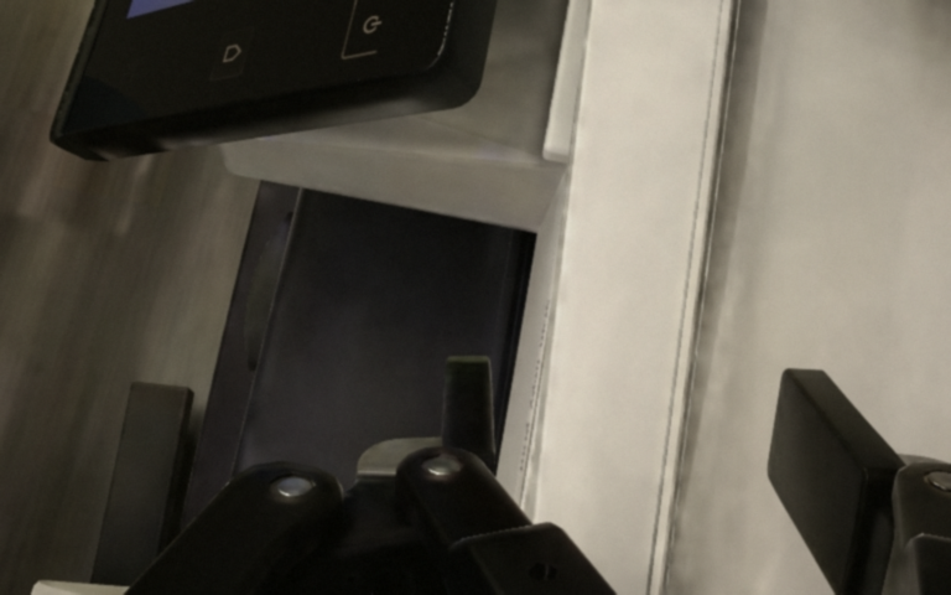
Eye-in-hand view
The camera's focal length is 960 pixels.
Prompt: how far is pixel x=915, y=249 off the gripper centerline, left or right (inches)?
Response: My estimate is 3.9 inches to the right.

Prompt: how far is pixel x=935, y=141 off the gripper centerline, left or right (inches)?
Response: My estimate is 4.4 inches to the right.

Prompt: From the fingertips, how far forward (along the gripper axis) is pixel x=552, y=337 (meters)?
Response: Pixel x=552, y=337 is 0.067 meters ahead.

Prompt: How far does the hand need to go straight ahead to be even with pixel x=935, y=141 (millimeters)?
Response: Roughly 130 millimeters ahead of the tips.

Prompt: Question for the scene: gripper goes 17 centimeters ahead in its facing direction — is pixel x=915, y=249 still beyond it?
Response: no

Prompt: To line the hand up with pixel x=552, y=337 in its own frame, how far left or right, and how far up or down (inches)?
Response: It's 0.3 inches to the left and 0.5 inches down.

